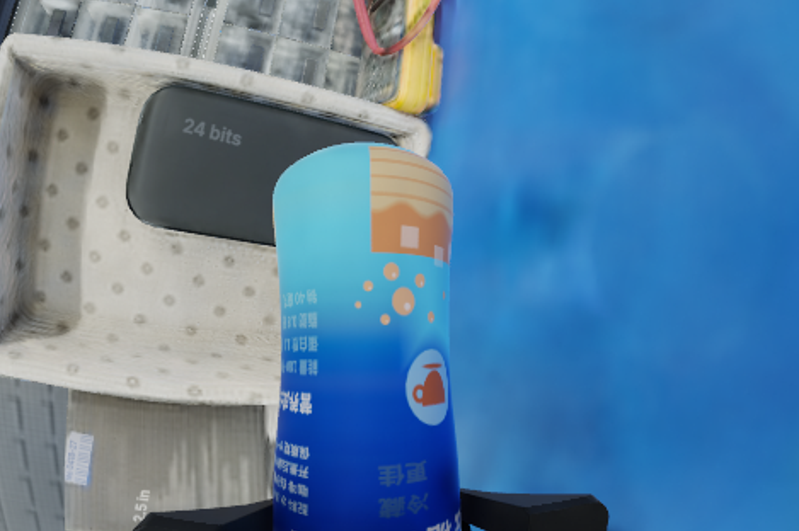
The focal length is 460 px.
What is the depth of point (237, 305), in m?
0.40
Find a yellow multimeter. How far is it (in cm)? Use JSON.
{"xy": [406, 29], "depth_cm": 35.4}
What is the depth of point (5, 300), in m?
0.29
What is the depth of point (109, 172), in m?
0.34
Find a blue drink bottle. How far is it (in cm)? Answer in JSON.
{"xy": [331, 487], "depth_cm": 10.6}
